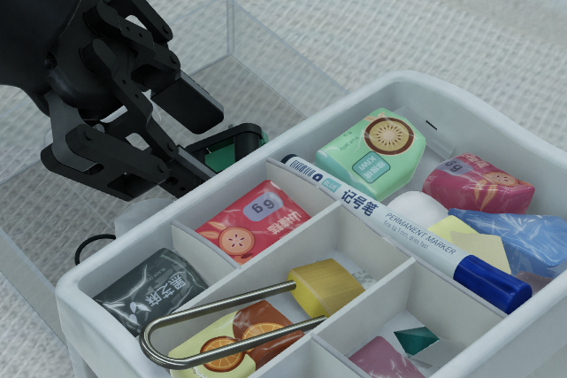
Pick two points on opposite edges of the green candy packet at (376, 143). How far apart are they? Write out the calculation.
Physical size ≈ 3.9 cm
Endpoints: (360, 120), (405, 184)
Size in the image = √((405 − 360)² + (184 − 120)²) = 78 px
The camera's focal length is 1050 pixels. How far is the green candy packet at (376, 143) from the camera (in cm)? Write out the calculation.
Depth = focal length × physical size ÷ size in the image = 1050 × 3.9 ÷ 78 = 52.5 cm
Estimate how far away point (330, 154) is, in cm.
50.9
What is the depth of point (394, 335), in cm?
46.2
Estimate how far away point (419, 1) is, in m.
0.883
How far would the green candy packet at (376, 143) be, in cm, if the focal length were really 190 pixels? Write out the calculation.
Depth = focal length × physical size ÷ size in the image = 190 × 3.9 ÷ 78 = 9.5 cm
